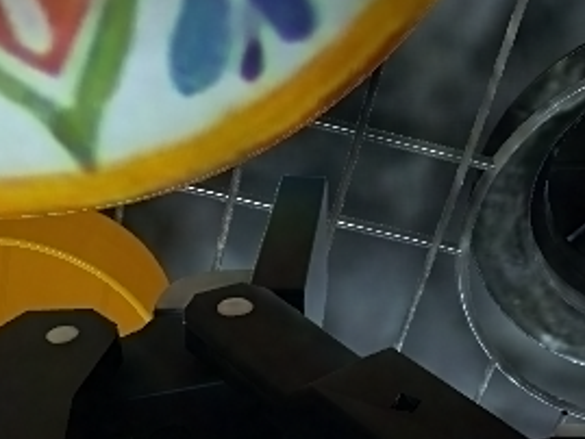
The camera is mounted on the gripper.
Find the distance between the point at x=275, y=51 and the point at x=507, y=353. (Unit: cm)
14.2 cm
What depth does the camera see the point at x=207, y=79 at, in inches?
8.6 in
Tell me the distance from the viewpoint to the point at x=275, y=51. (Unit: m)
0.213 m
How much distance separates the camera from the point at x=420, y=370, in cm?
9.7 cm
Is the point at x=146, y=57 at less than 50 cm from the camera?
yes
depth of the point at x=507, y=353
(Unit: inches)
12.1 in
